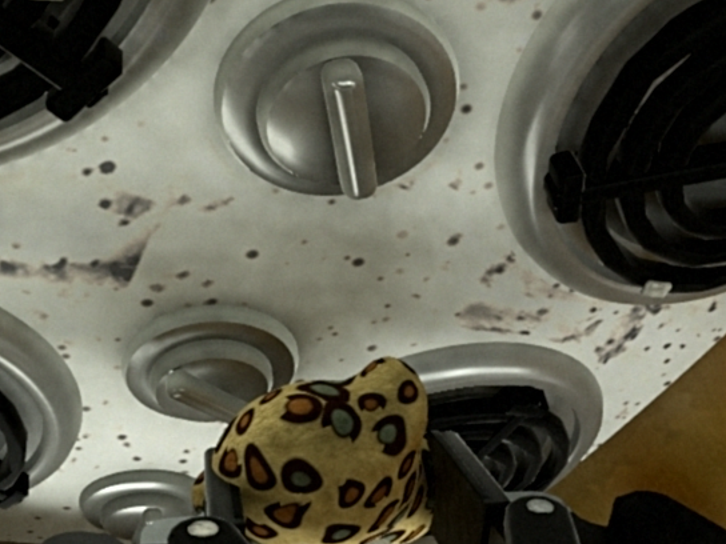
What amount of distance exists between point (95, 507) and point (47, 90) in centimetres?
19.1

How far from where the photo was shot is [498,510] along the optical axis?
0.14 m

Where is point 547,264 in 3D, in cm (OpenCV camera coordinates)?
(5.0, -0.3, 20.7)

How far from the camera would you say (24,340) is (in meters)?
0.19

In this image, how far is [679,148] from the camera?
0.17 m

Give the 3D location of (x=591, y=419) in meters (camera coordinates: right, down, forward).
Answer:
(0.086, 0.051, 0.275)

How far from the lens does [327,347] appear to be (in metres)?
0.23

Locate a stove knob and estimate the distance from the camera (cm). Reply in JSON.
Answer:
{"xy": [318, 54], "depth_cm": 14.5}

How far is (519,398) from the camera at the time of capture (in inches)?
9.60

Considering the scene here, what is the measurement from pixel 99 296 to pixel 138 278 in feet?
0.04

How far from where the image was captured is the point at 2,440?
0.23 meters

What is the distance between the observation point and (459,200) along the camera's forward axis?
0.639 ft

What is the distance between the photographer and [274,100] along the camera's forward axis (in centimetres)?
14.9
